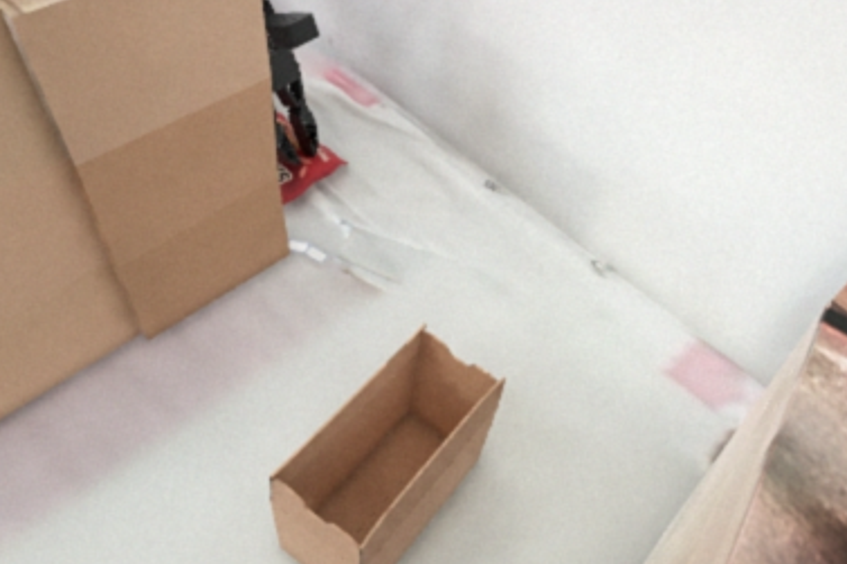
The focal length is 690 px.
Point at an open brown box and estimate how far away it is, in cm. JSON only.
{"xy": [342, 486], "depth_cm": 76.8}
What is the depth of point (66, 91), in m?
0.554
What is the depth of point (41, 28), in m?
0.509
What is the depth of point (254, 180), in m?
0.800
